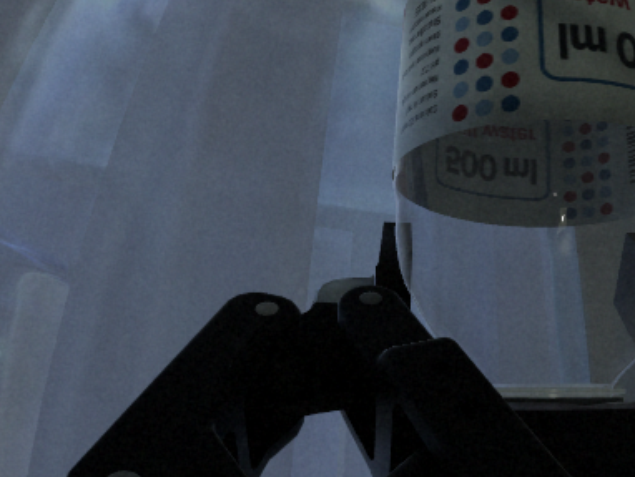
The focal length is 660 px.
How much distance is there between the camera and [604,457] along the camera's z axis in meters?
0.08

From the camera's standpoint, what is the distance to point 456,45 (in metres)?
0.11

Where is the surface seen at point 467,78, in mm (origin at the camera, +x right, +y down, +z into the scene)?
(26, -27, 110)

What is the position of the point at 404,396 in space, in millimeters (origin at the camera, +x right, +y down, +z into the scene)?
(12, 22, 91)

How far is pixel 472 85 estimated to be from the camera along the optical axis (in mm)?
109

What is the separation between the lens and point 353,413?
0.12m

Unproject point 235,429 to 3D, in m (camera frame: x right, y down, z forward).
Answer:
(-0.013, 0.030, 0.100)

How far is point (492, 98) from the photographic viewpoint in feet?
0.35

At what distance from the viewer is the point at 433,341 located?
0.326 feet

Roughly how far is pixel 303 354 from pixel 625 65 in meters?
0.07

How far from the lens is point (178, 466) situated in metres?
0.08

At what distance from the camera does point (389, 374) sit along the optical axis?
9.6 cm

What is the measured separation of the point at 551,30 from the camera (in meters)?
0.10
